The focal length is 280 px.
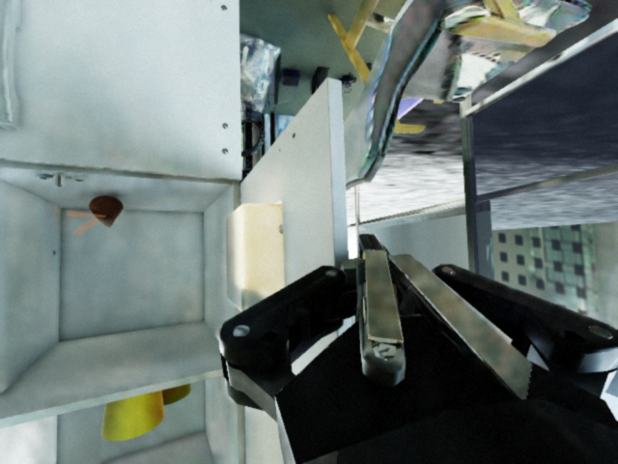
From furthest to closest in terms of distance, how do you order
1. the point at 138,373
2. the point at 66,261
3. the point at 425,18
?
the point at 425,18
the point at 66,261
the point at 138,373

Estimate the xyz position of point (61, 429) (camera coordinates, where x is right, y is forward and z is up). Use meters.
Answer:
(-0.423, 0.482, -0.337)

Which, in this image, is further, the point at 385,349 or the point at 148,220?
the point at 148,220

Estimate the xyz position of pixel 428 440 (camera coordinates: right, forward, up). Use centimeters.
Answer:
(1.7, 4.0, -3.0)

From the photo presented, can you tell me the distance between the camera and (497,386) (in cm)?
7.1

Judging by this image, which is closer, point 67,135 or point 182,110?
point 67,135

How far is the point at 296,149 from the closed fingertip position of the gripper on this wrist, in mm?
81

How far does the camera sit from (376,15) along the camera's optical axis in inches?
49.35

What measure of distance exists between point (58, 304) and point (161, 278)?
6.34 inches

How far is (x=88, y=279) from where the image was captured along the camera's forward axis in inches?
20.20

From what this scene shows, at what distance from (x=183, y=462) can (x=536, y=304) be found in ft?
2.064

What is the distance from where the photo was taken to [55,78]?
284mm

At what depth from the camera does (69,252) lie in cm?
50.3

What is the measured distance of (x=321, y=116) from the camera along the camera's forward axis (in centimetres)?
15.7

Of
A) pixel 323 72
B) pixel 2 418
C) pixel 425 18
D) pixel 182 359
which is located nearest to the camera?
pixel 2 418

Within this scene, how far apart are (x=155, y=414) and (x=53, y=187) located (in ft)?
1.084

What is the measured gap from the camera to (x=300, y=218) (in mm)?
185

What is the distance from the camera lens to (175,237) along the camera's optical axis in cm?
58.5

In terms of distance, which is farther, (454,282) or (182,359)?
(182,359)

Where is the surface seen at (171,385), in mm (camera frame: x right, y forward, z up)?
(-159, 326, -177)

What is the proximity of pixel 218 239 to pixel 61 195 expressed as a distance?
0.223 m

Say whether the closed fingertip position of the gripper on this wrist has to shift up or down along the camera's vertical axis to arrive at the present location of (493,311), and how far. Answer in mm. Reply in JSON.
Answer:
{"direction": "down", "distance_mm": 19}

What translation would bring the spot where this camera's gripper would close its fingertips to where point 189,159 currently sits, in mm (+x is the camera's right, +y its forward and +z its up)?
(-179, 165, 98)

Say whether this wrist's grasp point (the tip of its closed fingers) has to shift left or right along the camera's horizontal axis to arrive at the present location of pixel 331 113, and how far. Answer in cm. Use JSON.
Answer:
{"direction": "left", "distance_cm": 2.3}

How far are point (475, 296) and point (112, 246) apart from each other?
60.8 centimetres

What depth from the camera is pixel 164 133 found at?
328 mm

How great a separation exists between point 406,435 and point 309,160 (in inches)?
5.89
